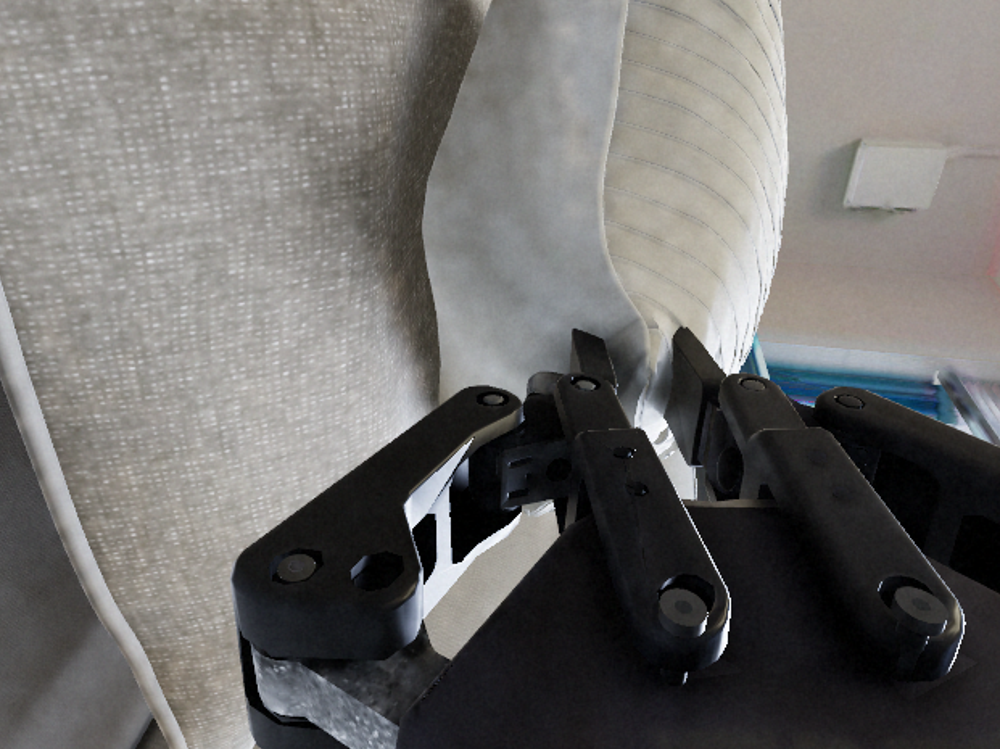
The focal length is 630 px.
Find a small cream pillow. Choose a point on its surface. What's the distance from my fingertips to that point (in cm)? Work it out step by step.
Where the fingertips would meet: at (625, 352), depth ≈ 16.8 cm
Small cream pillow: at (604, 39), depth ≈ 20.3 cm
Forward = object depth - fingertip depth = 20.3 - 16.8 = 3.5 cm
Right of the fingertips ≈ -0.1 cm
Down from the fingertips ≈ -9.7 cm
Distance = √(forward² + right² + down²) = √(3.5² + (-0.1)² + (-9.7)²) = 10.3 cm
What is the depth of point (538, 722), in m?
0.061
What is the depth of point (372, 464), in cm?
9.6
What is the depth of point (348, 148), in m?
0.199
